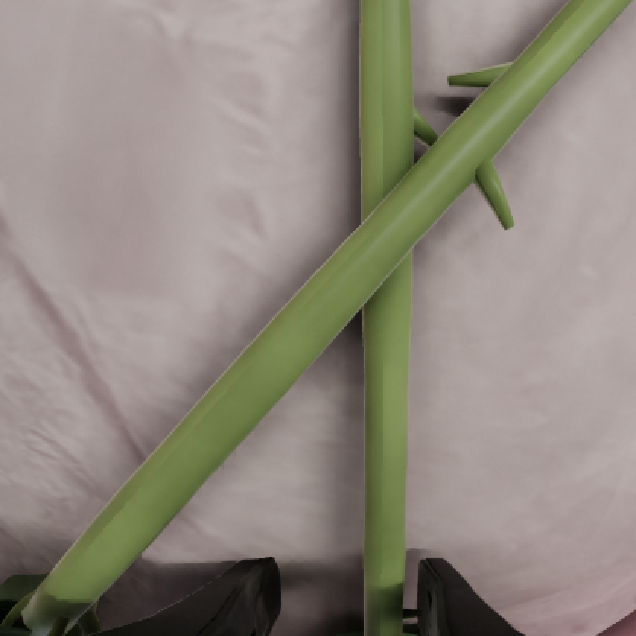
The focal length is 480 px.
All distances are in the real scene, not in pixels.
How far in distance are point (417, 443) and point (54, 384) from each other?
0.183ft

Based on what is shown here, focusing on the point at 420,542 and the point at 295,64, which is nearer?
the point at 295,64

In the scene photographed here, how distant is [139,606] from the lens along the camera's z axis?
3.02 inches

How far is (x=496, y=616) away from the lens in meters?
0.052

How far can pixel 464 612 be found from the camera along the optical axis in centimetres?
5.5

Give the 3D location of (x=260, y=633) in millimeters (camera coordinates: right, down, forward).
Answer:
(-12, 58, 75)

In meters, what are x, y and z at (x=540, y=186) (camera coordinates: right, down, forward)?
(0.027, -0.016, 0.052)

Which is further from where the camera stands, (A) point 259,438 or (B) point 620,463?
(B) point 620,463

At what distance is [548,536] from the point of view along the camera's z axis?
9.0 cm

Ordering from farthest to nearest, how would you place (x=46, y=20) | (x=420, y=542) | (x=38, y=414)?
(x=420, y=542) > (x=38, y=414) > (x=46, y=20)

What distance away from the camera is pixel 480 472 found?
0.258 ft

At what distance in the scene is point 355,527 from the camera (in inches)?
3.21

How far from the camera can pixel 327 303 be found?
0.042 m

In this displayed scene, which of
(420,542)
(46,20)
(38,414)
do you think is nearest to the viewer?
(46,20)

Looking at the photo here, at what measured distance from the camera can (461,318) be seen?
0.060 m

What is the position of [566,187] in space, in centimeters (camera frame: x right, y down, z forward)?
(3.2, -1.6, 5.3)

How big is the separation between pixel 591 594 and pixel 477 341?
11.0 cm

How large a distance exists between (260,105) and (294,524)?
6.6 centimetres

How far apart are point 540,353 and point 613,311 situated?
1.6cm

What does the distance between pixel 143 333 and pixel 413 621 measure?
96 millimetres

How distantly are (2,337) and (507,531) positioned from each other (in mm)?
99

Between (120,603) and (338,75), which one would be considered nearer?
(338,75)

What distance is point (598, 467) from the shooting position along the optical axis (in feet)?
0.282
